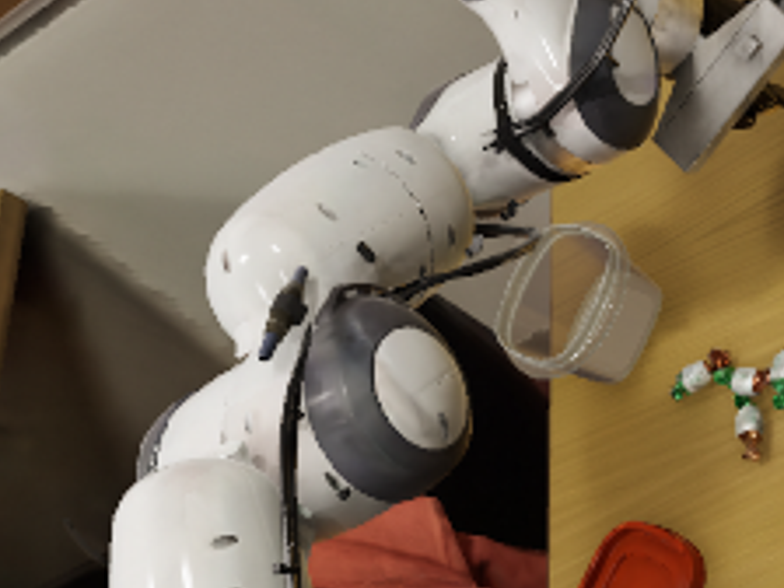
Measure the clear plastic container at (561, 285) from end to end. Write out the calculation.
True size: about 12.0 cm
Opposite edges: (546, 377), (617, 234)
Apparent size = sqrt((617 - 546)^2 + (377 - 234)^2) = 160 px
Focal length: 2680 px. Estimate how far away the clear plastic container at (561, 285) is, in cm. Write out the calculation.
Depth = focal length * true size / apparent size = 2680 * 12.0 / 160 = 201.0 cm
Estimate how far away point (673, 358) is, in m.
2.023
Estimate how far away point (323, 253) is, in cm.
151.8
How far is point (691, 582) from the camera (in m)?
1.877
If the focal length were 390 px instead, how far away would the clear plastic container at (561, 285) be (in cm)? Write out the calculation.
Depth = focal length * true size / apparent size = 390 * 12.0 / 160 = 29.2 cm
